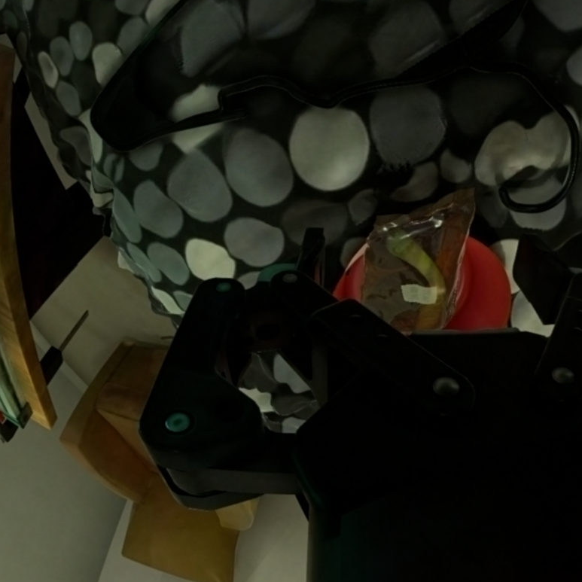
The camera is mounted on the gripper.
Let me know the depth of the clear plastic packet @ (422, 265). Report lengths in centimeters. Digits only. 19.5
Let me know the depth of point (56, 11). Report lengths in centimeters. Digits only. 19.0
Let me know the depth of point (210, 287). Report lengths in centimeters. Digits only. 11.0
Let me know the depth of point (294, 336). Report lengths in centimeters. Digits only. 11.8
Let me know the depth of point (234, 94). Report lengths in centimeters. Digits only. 20.1
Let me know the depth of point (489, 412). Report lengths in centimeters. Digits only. 6.9
